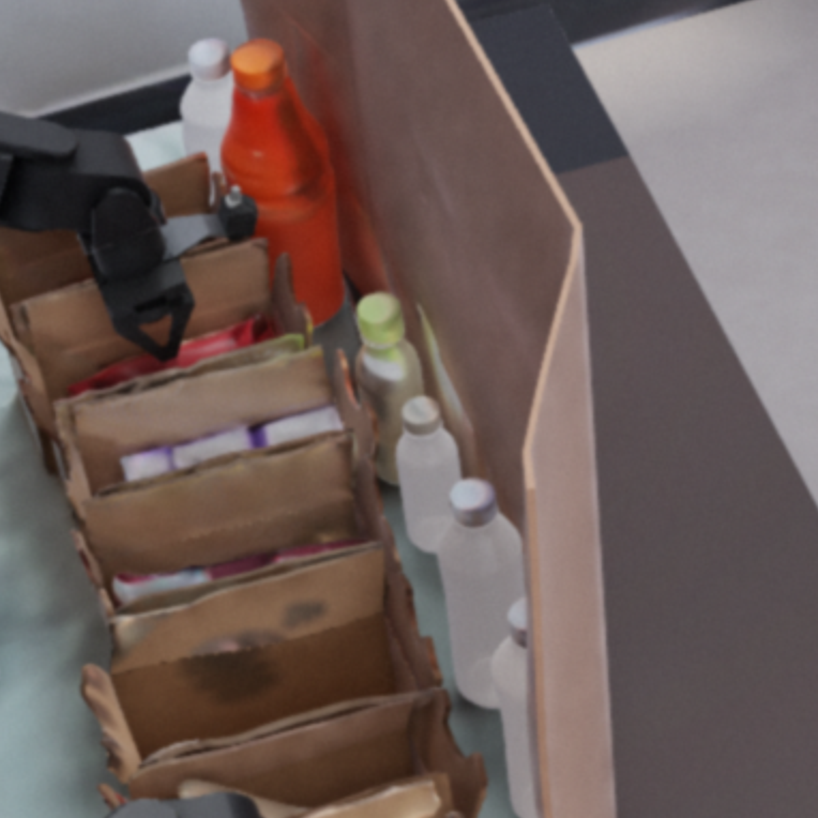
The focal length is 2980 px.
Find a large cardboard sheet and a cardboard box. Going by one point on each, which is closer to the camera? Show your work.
Large cardboard sheet: at (440, 138), depth ≈ 214.1 cm
Cardboard box: at (103, 474), depth ≈ 240.4 cm
Depths: 214.1 < 240.4
Closer to the camera: large cardboard sheet
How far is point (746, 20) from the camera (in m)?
3.63
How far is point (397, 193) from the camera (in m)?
2.38
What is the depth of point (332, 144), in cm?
255.0
